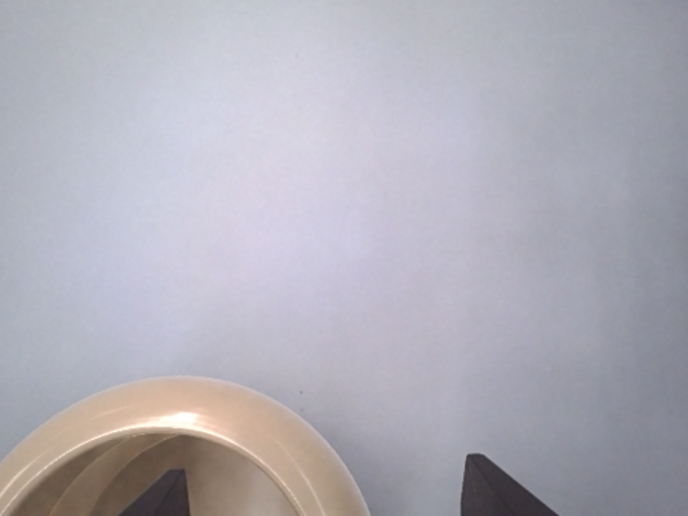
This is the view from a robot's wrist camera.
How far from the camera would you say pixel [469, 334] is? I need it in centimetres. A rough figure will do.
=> 24 cm from the camera.
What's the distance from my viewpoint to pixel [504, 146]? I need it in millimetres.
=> Close to 271 mm.
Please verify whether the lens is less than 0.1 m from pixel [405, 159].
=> no
